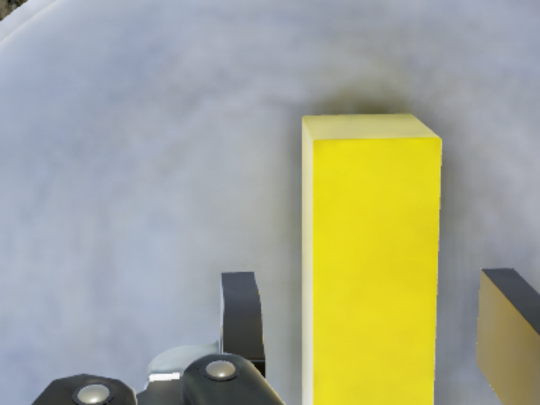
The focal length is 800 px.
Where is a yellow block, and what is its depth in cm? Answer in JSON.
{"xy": [366, 377], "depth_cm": 17.1}
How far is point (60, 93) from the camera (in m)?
0.17
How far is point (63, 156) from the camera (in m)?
0.18
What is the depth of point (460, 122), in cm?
18.4
